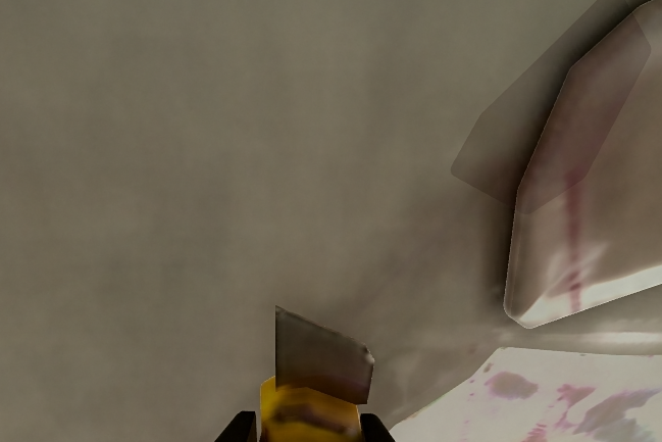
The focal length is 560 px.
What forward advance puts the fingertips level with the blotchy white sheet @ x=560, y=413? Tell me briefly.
2.1 inches more.
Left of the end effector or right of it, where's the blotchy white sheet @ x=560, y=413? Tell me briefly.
Going by the photo, right.
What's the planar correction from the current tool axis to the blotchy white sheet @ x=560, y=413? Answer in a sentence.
It's 3.1 inches right and 1.9 inches down in the gripper's frame.
